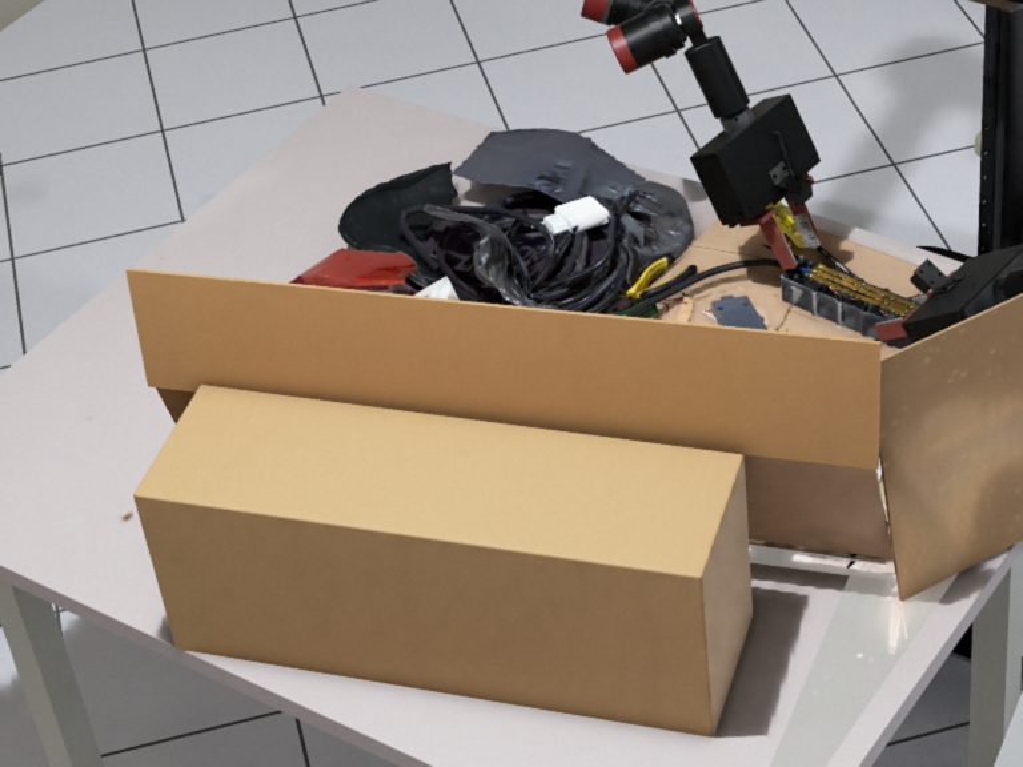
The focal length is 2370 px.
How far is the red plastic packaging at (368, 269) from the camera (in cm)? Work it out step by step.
True size ≈ 11.8 cm
Endpoints: (313, 266), (412, 272)
Apparent size = sqrt((412 - 313)^2 + (272 - 266)^2) = 99 px
Distance from the camera = focal length * true size / apparent size = 2370 * 11.8 / 99 = 282.5 cm
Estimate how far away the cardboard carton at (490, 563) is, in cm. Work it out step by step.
True size ≈ 59.1 cm
Endpoints: (140, 517), (752, 599)
Apparent size = sqrt((752 - 140)^2 + (599 - 517)^2) = 617 px
Distance from the camera = focal length * true size / apparent size = 2370 * 59.1 / 617 = 227.0 cm
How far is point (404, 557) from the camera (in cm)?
219.8
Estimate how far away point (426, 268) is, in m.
2.816
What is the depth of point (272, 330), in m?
2.315
